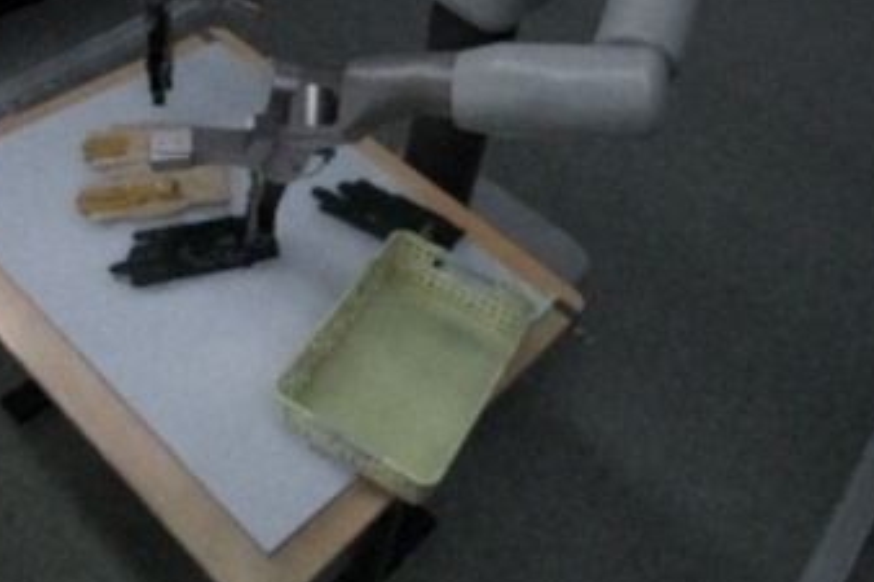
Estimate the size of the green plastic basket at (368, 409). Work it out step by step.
Physical size ≈ 28.5 cm
Opposite edges: (339, 460), (461, 258)
Size in pixels = √((461 - 339)² + (460 - 258)²) = 236 px
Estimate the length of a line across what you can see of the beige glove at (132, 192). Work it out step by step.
Physical size ≈ 20.2 cm
Opposite edges: (75, 197), (229, 186)
Size in pixels = √((229 - 75)² + (197 - 186)²) = 154 px
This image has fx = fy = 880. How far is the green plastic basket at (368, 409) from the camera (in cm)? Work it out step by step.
Depth = focal length · physical size / size in pixels = 880 · 28.5 / 236 = 106.3 cm
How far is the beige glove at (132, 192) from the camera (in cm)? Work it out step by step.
Depth = focal length · physical size / size in pixels = 880 · 20.2 / 154 = 115.4 cm
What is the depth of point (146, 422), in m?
0.99
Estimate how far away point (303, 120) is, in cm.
88.2
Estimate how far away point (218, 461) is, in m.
0.97
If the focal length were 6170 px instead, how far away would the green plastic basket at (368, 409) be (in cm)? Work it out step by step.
Depth = focal length · physical size / size in pixels = 6170 · 28.5 / 236 = 745.1 cm
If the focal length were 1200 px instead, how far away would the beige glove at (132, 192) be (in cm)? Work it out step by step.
Depth = focal length · physical size / size in pixels = 1200 · 20.2 / 154 = 157.4 cm
